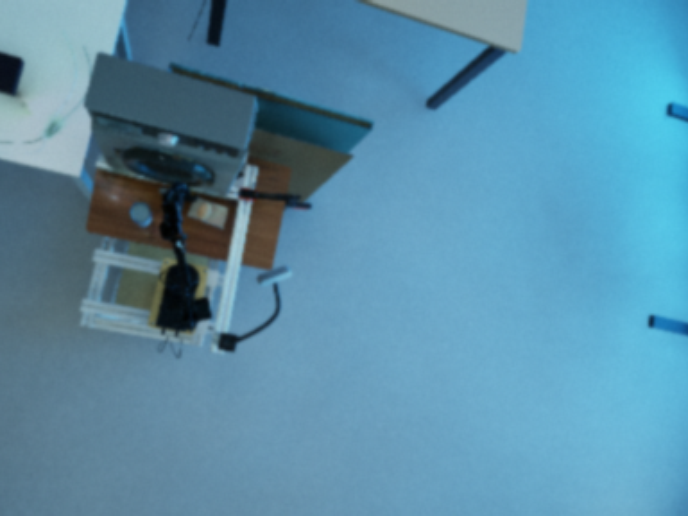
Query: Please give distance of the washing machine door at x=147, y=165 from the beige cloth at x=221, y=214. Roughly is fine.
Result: They're about 0.3 metres apart.
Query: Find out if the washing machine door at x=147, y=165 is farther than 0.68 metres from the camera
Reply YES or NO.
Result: YES
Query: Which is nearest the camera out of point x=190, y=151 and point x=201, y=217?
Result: Point x=190, y=151 is the nearer one.
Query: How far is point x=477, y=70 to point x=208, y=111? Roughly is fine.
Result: 1.5 metres or so.
